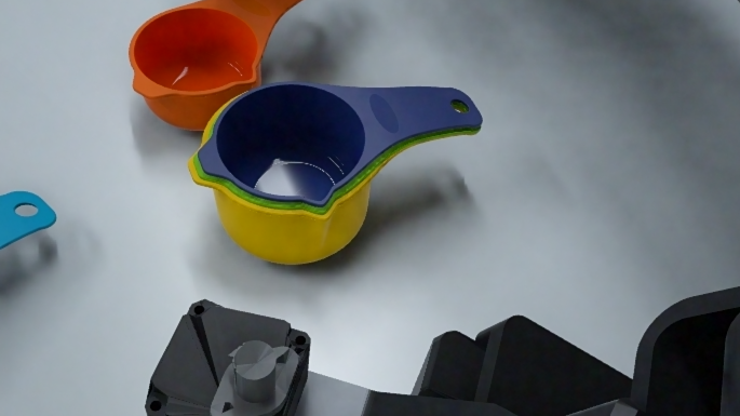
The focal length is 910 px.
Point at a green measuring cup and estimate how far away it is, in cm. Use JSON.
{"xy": [354, 183], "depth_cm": 42.4}
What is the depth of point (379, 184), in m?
0.497
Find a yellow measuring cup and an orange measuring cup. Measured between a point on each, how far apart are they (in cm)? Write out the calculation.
Yellow measuring cup: at (301, 238), depth: about 43.3 cm
Orange measuring cup: at (211, 58), depth: about 53.7 cm
Gap across the image: about 12.4 cm
Depth gap = 53.7 - 43.3 = 10.4 cm
Distance = sqrt(gap across the image^2 + depth gap^2) = sqrt(12.4^2 + 10.4^2) = 16.2 cm
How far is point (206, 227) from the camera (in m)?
0.471
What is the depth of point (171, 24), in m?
0.515
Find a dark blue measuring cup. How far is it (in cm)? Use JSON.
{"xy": [282, 151], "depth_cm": 48.2}
